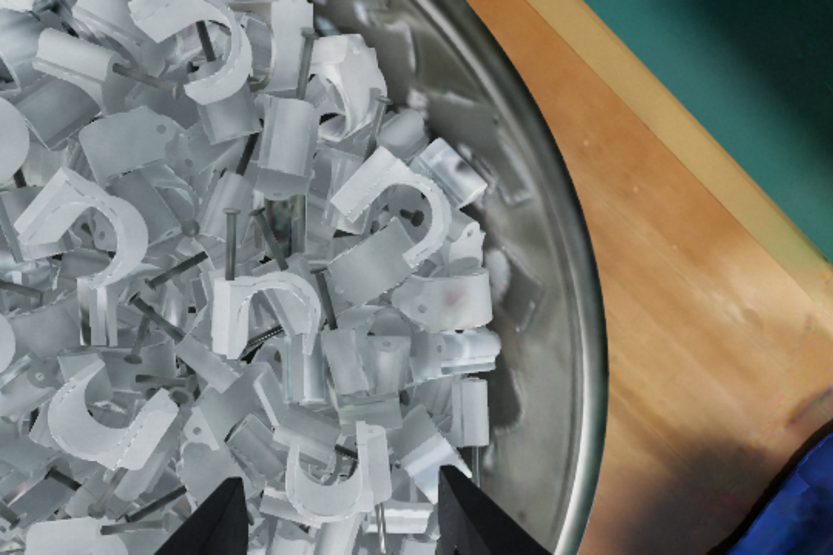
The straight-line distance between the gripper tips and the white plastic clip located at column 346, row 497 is 1.4 centimeters.
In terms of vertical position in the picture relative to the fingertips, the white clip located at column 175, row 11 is further up.
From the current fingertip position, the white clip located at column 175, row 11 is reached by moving 3.0 centimeters left, 8.9 centimeters up and 3.3 centimeters forward.
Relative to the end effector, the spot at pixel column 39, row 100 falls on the left.
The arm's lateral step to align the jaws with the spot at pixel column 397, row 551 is 1.5 centimeters right.
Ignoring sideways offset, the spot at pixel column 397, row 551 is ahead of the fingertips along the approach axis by 2.3 centimeters.
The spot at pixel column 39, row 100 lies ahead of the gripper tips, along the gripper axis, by 4.1 centimeters.
